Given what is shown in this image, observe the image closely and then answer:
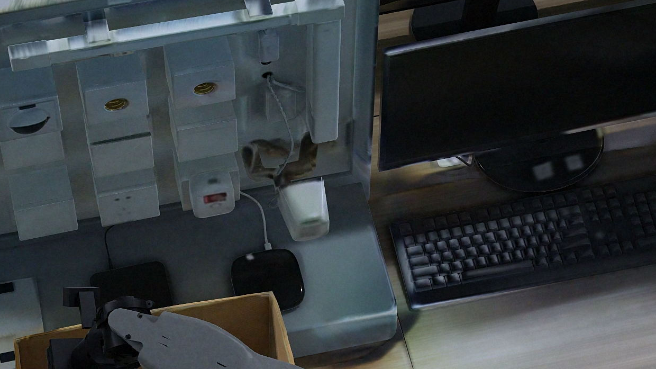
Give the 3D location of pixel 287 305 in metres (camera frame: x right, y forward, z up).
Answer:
(-0.060, 3.451, -0.179)

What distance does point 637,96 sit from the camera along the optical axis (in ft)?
11.79

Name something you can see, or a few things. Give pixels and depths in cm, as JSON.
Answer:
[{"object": "black keyboard", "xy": [626, 228], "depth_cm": 361.3}, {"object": "black monitor", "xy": [455, 100], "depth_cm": 348.1}]

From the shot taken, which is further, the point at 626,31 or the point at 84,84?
the point at 626,31

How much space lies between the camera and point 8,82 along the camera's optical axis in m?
3.12

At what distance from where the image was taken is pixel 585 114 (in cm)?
359.9

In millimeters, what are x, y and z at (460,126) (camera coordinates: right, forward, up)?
(202, 3545, 88)

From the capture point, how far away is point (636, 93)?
358.6 centimetres

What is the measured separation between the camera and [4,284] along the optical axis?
3476mm

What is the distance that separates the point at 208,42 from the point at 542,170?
733 mm

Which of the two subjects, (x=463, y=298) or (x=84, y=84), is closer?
(x=84, y=84)

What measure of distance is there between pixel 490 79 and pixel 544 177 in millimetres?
270

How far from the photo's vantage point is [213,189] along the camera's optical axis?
3342 millimetres

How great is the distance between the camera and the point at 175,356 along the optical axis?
2.79 m

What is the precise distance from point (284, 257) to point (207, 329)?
2.306 feet

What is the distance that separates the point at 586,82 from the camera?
138.84 inches

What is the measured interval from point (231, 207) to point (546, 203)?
0.53m

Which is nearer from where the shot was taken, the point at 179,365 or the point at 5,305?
the point at 179,365
